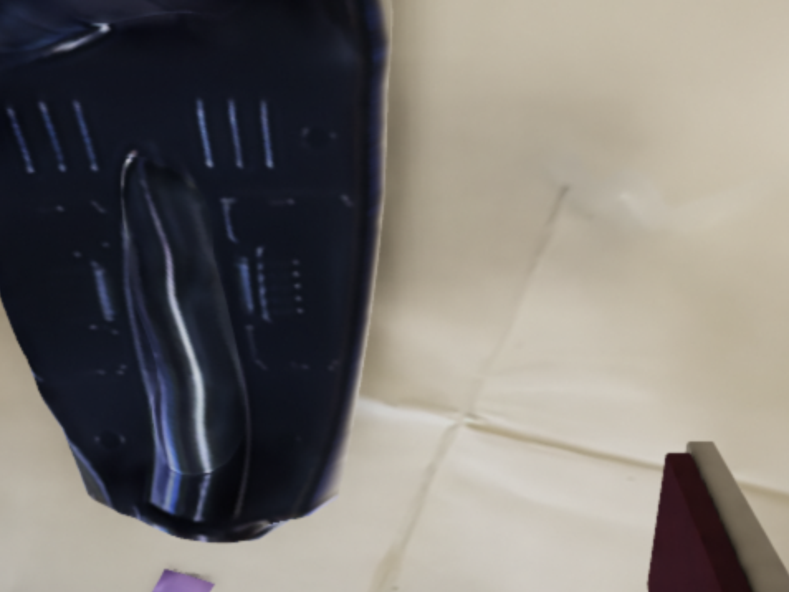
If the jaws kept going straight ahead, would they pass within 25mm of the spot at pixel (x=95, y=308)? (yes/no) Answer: No
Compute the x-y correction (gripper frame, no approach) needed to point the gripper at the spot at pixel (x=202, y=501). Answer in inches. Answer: Move 1.2in left and 2.2in down.
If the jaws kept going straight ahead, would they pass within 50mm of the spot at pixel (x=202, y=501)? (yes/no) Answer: No
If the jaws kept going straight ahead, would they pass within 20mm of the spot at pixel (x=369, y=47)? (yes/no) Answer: No
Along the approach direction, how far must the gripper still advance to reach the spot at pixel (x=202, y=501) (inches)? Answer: About 2.9in.
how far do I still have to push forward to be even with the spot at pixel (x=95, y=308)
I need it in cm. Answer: The spot at pixel (x=95, y=308): 7.3cm.
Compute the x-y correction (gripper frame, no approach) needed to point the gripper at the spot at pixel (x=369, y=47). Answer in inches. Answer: Move the gripper 0.3in right and 1.9in up.
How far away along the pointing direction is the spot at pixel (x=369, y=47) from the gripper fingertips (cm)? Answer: I'd say 6.1cm.
